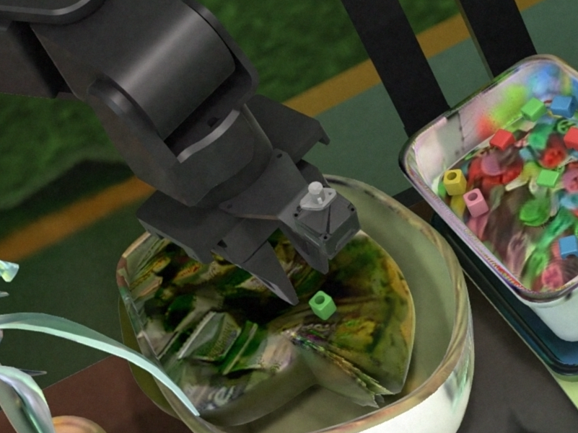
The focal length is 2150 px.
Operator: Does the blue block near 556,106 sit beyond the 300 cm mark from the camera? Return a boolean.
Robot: false
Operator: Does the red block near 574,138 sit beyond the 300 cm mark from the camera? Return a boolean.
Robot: false
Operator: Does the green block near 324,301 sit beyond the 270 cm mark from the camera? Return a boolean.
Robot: false
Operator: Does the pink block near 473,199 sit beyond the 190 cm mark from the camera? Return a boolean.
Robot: false
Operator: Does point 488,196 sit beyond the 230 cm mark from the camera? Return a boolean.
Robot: false
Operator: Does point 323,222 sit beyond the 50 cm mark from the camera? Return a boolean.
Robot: true
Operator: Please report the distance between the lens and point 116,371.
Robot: 139 cm
